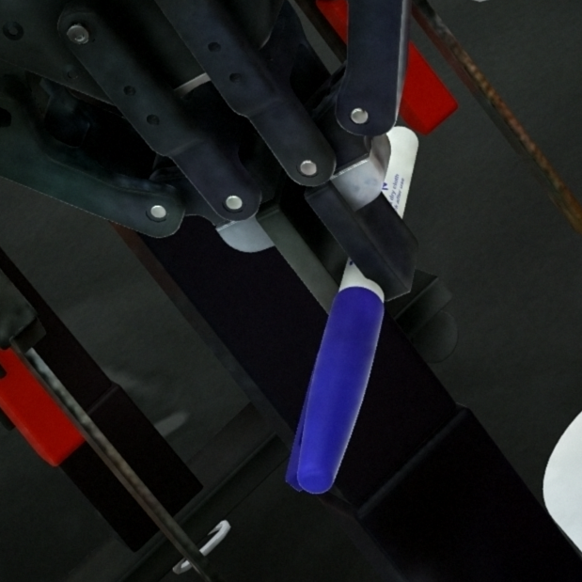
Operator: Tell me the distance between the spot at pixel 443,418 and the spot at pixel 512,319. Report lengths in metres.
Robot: 1.0 metres
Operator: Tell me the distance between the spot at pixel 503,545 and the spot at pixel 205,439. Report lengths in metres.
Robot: 1.2 metres
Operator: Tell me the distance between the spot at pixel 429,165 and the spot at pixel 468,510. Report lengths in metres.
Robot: 1.4 metres
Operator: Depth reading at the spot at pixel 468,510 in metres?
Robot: 1.1 metres
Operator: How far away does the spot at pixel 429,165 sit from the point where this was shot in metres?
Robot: 2.4 metres
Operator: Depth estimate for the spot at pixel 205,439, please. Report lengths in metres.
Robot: 2.2 metres
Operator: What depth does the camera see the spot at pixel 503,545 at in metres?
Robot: 1.1 metres
